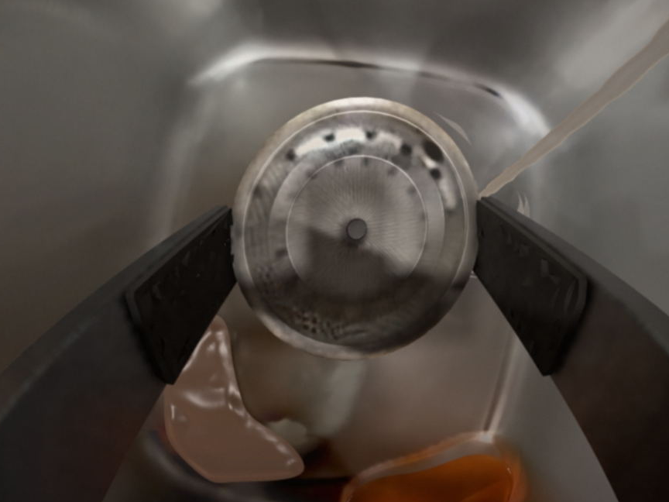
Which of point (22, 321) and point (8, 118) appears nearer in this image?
point (8, 118)

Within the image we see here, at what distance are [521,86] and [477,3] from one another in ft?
0.30

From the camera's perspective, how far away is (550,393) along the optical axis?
0.18m

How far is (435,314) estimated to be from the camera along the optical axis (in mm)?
88

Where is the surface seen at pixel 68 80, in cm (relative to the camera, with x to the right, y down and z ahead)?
(-16.2, -10.0, 12.1)

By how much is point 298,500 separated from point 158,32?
40.7 centimetres

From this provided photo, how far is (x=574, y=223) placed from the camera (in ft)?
0.61

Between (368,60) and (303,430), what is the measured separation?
0.32m

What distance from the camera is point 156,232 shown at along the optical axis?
23.8cm

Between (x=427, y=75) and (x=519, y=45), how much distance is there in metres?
0.09

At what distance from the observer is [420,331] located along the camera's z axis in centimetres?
8.9

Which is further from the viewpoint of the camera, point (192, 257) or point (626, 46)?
point (626, 46)

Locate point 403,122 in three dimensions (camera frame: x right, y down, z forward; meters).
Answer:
(0.021, -0.038, 0.088)

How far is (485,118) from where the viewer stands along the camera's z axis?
0.761 feet

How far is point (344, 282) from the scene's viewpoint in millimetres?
98

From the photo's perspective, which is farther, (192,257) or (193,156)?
(193,156)

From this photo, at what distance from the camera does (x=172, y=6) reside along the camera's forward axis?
16.4 centimetres
